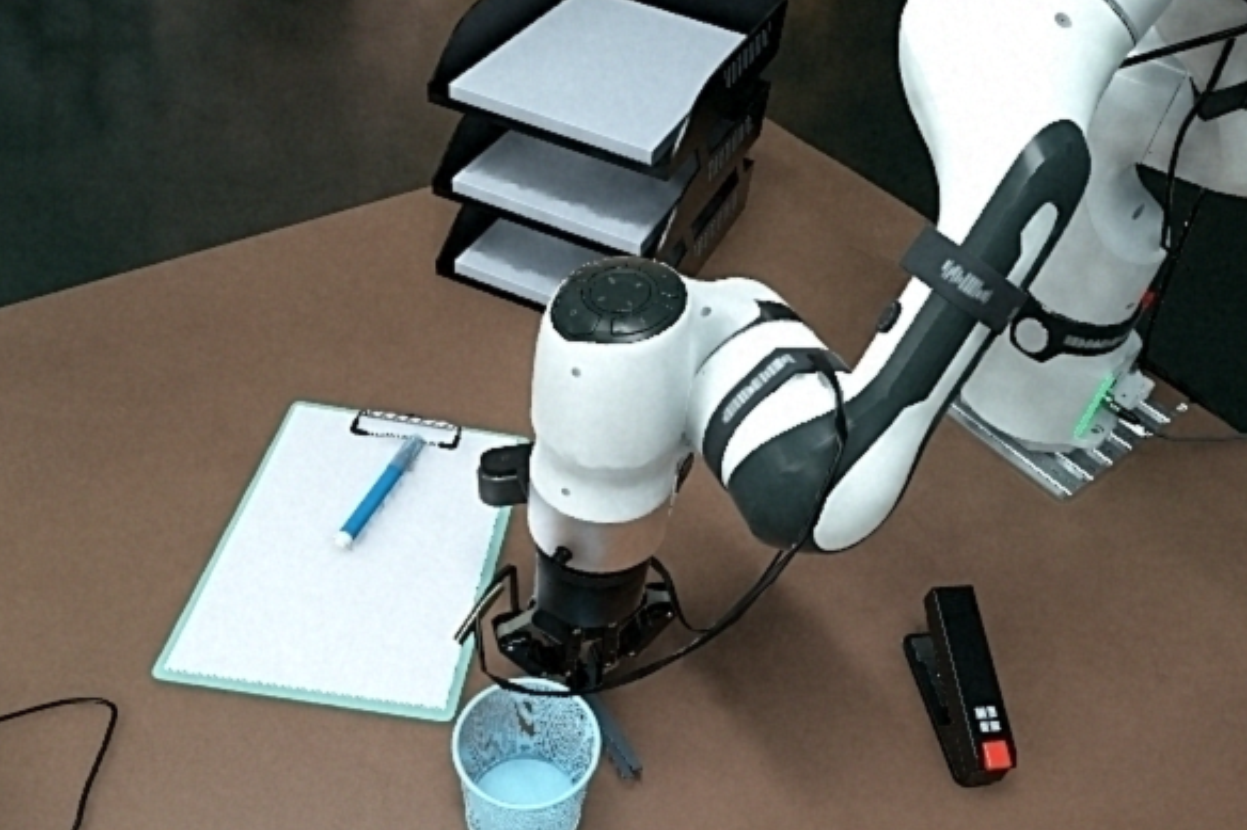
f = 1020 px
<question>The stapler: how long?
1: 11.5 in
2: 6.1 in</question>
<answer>2</answer>
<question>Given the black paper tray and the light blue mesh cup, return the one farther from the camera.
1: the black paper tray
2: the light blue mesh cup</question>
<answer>1</answer>
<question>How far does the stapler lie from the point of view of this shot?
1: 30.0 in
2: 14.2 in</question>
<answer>1</answer>
